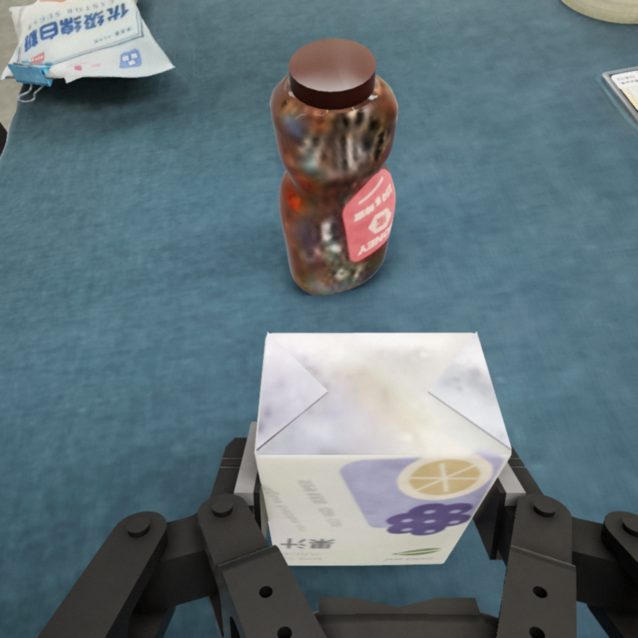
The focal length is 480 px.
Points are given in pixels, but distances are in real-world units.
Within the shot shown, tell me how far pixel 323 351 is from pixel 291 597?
6.3 cm

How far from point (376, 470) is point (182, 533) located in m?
0.049

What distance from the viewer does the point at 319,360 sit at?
0.133m

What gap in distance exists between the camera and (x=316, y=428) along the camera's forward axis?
0.391 ft

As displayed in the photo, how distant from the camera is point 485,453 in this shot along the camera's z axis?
11.5 cm

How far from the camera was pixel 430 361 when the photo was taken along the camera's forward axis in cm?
13.3

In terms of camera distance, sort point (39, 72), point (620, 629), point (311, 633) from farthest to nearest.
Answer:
point (39, 72), point (620, 629), point (311, 633)

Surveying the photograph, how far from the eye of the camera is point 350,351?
0.445ft

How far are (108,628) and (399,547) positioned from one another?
0.328 ft

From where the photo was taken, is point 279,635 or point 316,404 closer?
point 279,635

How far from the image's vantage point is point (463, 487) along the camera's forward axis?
0.416 feet

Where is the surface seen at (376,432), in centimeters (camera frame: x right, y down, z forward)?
(1.4, 2.8, 11.8)

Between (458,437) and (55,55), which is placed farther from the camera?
(55,55)

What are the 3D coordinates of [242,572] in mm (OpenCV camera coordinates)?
(-15, 49, 93)

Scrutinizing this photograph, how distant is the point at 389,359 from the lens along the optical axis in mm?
134

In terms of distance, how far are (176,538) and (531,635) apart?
7.7cm

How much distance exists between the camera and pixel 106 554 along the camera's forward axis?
0.339 feet

